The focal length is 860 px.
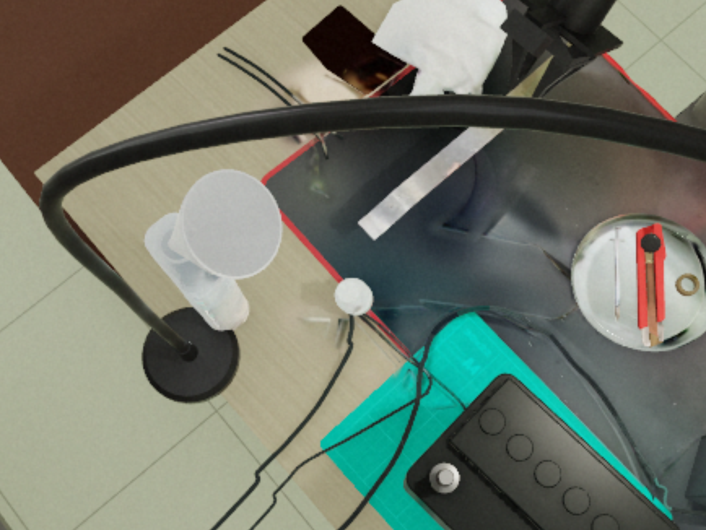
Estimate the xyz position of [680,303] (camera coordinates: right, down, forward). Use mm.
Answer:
(355, 42, 931)

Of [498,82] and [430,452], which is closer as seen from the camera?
[430,452]

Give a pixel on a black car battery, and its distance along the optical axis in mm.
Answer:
(508, 478), 690 mm

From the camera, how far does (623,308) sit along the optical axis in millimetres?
931

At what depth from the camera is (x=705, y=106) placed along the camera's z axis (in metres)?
1.553

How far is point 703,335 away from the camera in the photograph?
0.923m

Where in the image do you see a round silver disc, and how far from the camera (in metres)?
(592, 291), 0.937 metres

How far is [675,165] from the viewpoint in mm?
980

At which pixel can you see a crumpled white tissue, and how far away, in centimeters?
(431, 31), 102.3 centimeters

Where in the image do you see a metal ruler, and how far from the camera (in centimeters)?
(396, 199), 90.9 centimeters

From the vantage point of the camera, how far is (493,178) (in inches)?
38.59

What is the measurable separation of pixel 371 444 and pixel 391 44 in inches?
18.29

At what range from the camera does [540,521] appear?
2.231ft

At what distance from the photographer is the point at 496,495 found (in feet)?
2.278

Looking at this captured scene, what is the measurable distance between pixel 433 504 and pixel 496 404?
0.319 feet

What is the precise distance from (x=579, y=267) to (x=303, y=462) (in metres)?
0.367

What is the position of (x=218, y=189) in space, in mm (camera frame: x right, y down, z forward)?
(-108, -61, 698)

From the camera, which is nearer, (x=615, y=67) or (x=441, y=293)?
(x=441, y=293)

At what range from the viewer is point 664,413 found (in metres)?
0.899

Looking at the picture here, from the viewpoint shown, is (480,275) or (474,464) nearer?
(474,464)

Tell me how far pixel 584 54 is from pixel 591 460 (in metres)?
0.422
